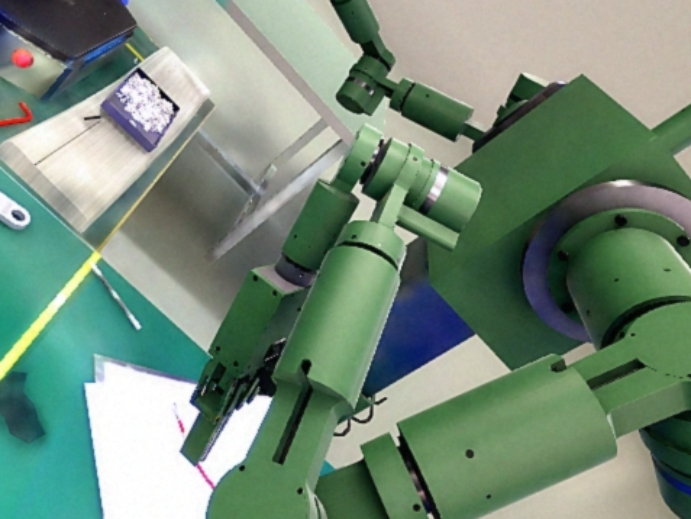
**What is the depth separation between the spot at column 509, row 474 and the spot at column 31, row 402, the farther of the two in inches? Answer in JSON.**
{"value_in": 5.8}

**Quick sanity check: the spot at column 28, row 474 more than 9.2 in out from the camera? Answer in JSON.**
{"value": true}

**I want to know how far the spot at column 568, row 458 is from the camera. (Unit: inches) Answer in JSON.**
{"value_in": 16.4}

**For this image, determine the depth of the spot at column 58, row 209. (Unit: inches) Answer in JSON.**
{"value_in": 28.4}

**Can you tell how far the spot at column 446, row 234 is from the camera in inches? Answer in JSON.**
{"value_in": 20.8}

